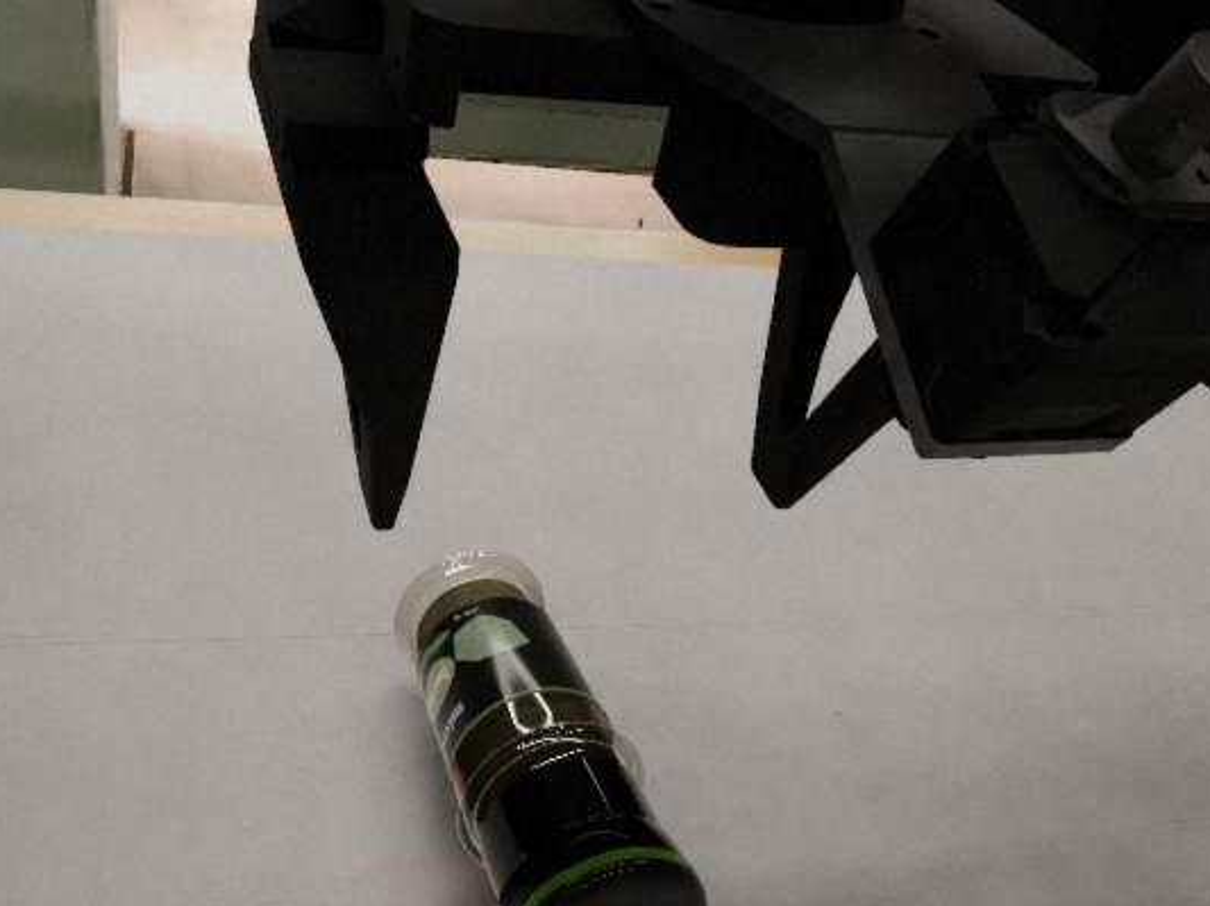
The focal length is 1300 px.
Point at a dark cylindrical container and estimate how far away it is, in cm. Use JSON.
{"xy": [459, 623], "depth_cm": 30.9}
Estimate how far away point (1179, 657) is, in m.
0.412
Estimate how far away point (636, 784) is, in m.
0.272
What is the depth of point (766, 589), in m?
0.409
